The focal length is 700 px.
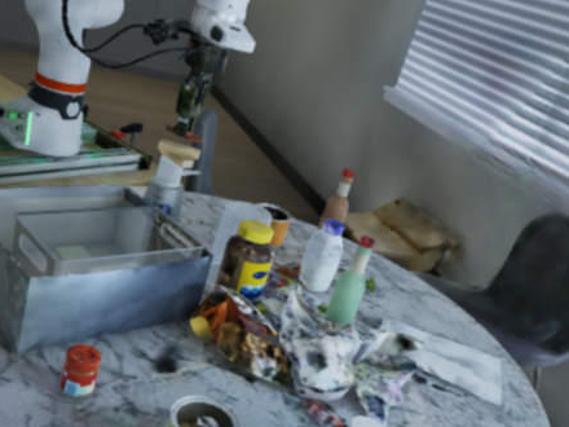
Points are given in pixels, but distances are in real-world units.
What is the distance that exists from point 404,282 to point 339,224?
279 mm

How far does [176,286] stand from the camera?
1.062 m

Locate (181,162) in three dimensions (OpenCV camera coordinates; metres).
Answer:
(-0.185, -0.092, 1.257)

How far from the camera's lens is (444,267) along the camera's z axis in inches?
115.22

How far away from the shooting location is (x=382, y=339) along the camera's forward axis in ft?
3.854

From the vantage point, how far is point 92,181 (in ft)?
5.279

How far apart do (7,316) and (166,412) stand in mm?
253

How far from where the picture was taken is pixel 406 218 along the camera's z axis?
3131 mm

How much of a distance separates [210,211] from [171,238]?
0.408 m

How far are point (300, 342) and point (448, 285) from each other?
1409 mm

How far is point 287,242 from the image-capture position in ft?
5.044

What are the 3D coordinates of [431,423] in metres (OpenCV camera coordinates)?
(0.217, 0.312, 1.061)

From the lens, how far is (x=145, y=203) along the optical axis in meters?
1.211

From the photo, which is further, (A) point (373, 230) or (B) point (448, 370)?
(A) point (373, 230)

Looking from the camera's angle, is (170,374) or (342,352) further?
(342,352)

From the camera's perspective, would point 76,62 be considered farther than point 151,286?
Yes

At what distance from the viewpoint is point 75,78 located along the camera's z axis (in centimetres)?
151.6
